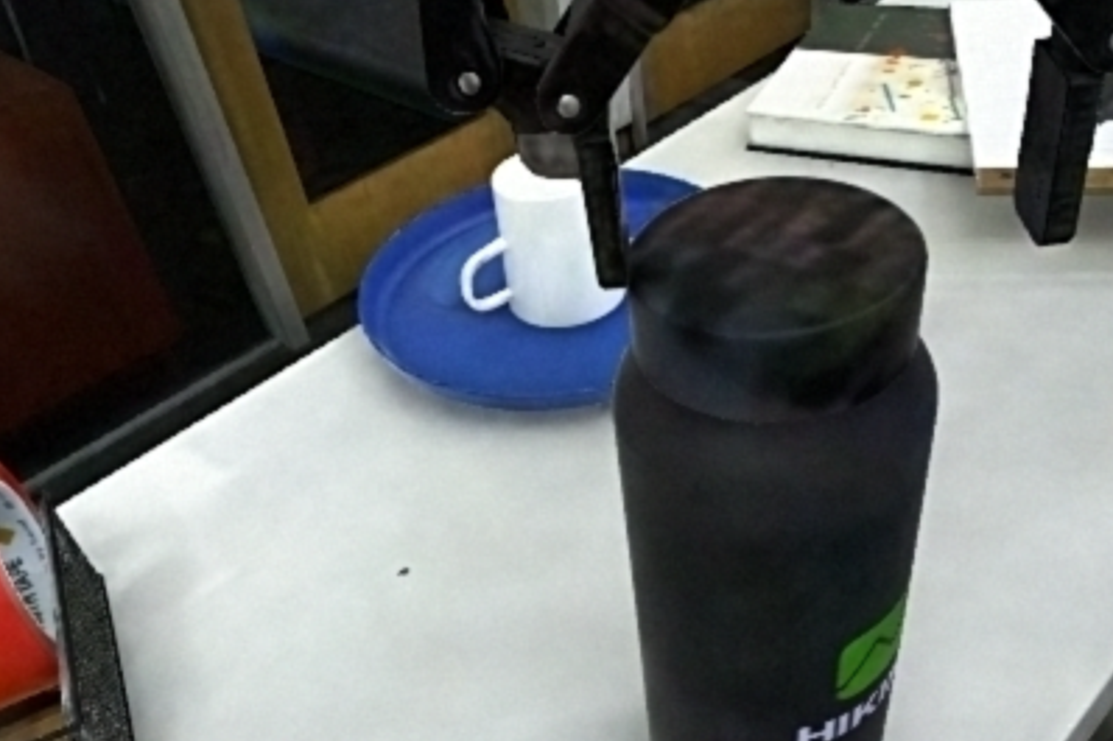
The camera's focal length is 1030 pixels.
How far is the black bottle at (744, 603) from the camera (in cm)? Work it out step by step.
True span ~ 7.5 cm
Endpoints: (634, 606), (905, 601)
Apparent span = sqrt((905 - 634)**2 + (606 - 601)**2) = 271 px
Distance = focal length * true span / apparent span = 1030 * 7.5 / 271 = 28.5 cm
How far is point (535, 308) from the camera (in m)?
0.608
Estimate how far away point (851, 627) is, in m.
0.271
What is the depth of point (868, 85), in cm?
74.0
